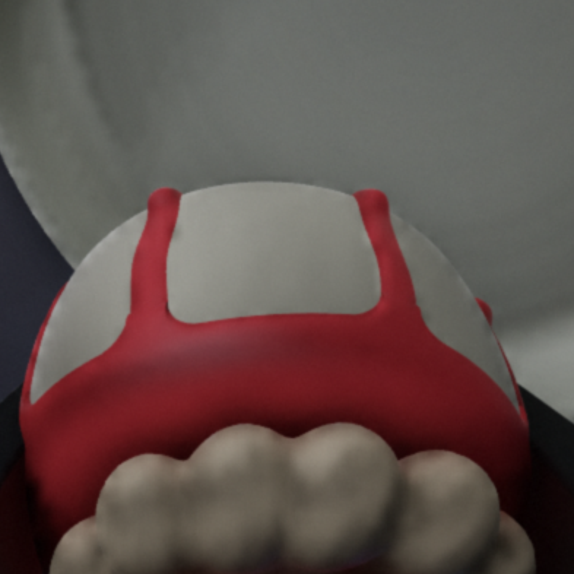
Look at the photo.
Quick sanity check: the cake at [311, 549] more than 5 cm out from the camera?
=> yes
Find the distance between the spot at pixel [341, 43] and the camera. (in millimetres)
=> 199 mm
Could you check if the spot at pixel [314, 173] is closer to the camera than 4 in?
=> no
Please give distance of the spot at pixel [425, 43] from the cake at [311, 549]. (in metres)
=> 0.143 m
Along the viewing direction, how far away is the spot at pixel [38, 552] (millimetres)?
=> 108 mm
